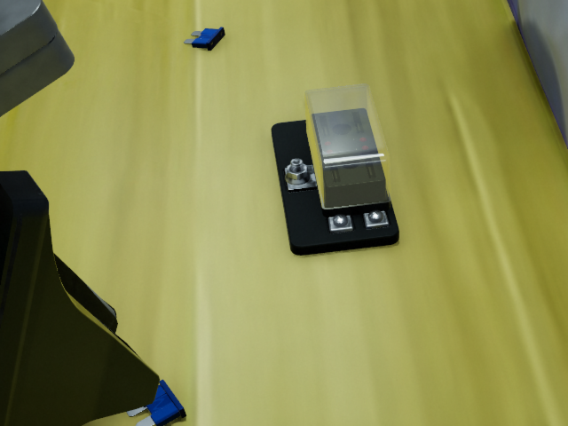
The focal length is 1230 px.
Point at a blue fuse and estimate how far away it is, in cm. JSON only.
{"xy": [208, 35], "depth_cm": 71.6}
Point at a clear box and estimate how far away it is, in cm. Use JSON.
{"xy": [363, 158], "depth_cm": 55.5}
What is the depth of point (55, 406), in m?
0.41
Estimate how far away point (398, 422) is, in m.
0.48
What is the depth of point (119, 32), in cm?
73.2
